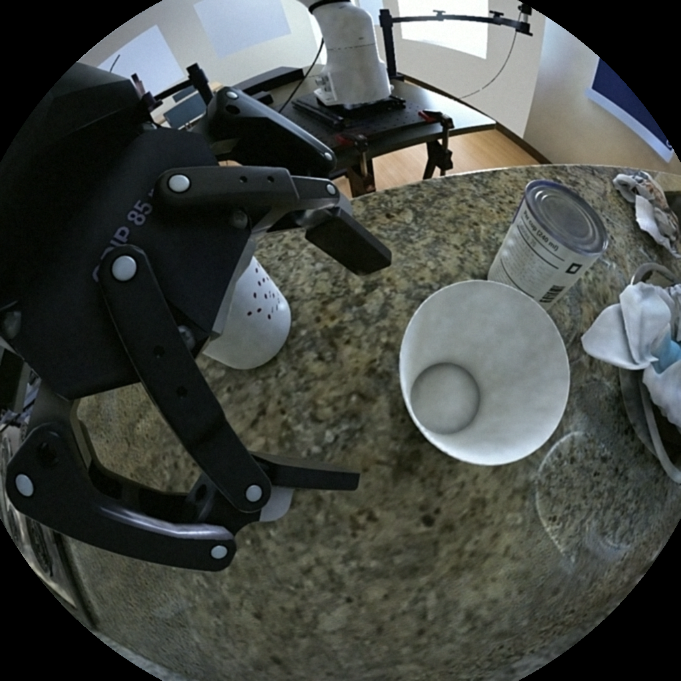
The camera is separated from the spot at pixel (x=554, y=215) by 0.128 m.
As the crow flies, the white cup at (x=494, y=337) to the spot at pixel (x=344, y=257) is 0.108 m.
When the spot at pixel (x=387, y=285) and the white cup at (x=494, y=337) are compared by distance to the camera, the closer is the white cup at (x=494, y=337).
